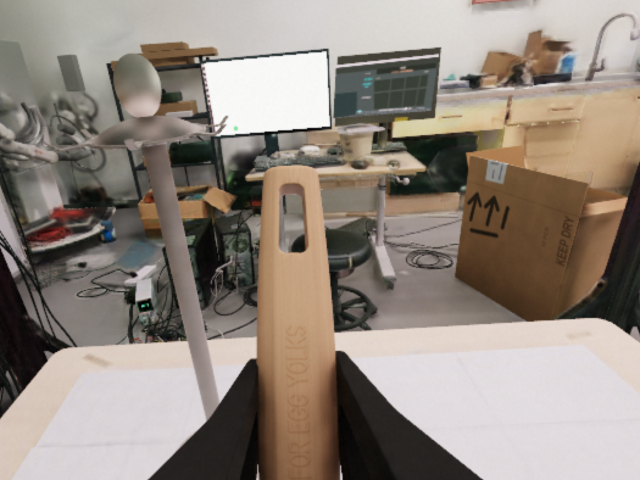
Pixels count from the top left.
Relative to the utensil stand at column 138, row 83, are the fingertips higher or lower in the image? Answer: lower
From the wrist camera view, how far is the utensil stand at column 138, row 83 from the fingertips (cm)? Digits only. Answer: 20.9
